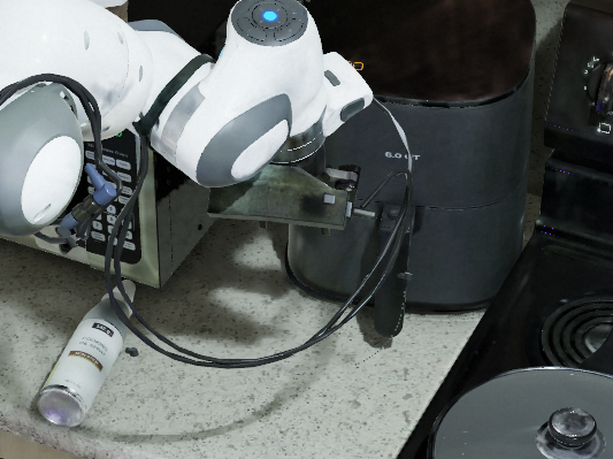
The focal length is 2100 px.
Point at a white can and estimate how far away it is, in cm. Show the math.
Location: (60, 405)
Edge pixels: (64, 349), (107, 374)
Span in the image = sqrt((107 - 64)^2 + (374 - 349)^2) = 50 px
Physical span: about 5.3 cm
Depth = focal length * physical span / span in the image = 2100 * 5.3 / 50 = 222.6 cm
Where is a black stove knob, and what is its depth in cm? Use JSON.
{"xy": [605, 86], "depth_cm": 221.7}
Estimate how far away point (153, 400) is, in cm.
224.3
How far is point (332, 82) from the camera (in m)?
2.01
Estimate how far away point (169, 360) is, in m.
2.29
